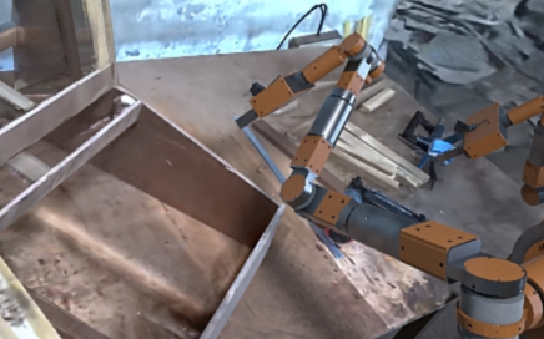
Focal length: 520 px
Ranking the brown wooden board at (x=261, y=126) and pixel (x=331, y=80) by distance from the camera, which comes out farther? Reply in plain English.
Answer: Between pixel (x=331, y=80) and the brown wooden board at (x=261, y=126), the one that lies farther from the camera is pixel (x=331, y=80).
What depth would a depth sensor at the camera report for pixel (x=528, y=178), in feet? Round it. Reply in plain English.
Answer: Relative to the camera, pixel (x=528, y=178) sits at a depth of 5 feet.
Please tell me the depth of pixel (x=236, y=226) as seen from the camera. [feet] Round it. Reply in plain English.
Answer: Pixel (x=236, y=226) sits 4 feet from the camera.
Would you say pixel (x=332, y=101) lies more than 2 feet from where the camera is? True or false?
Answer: True.
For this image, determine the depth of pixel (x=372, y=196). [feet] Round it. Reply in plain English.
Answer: The range from the camera to pixel (x=372, y=196) is 5 feet.
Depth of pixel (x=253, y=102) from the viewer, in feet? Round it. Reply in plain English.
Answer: Along the camera's viewing axis, pixel (x=253, y=102) is 4 feet out.
